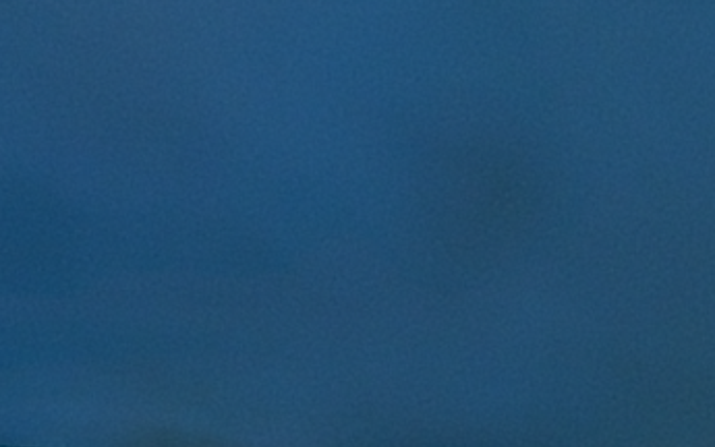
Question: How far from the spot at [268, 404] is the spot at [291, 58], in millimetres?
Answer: 15 mm

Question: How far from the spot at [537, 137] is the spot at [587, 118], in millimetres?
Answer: 2 mm

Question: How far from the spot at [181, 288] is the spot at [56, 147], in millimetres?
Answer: 8 mm

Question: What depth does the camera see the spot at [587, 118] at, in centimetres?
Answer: 6.2 cm

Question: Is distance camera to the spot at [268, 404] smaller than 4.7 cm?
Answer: No

